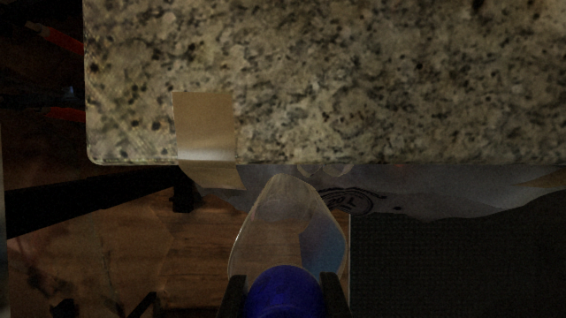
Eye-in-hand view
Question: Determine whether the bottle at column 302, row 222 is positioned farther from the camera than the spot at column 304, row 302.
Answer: yes

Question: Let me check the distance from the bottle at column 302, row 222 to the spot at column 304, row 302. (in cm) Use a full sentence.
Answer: The 3D distance between the bottle at column 302, row 222 and the spot at column 304, row 302 comes to 4.2 cm.

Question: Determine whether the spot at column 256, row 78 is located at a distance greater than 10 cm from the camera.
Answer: yes

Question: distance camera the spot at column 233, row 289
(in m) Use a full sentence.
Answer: Relative to the camera, the spot at column 233, row 289 sits at a depth of 0.077 m.

